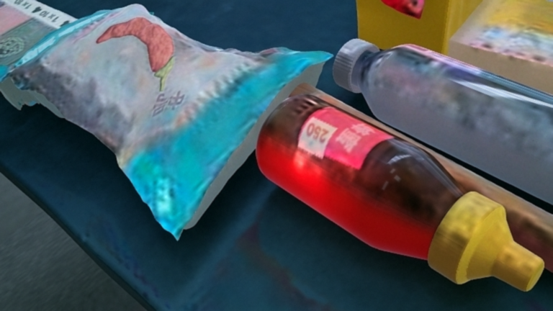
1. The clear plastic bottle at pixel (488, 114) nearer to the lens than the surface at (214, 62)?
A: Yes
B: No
A
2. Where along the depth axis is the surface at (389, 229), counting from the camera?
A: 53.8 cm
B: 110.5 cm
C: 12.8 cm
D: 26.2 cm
D
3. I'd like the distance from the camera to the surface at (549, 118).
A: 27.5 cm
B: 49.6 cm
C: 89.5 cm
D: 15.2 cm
A
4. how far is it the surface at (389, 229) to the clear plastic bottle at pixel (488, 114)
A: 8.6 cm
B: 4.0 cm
A
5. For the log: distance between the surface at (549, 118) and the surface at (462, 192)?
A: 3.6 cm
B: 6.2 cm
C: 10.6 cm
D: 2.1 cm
B
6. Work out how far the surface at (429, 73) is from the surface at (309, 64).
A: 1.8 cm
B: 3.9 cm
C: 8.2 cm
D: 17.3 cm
C
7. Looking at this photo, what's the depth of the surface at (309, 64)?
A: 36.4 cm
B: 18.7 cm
A
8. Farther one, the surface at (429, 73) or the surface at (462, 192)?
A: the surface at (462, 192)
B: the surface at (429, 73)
B
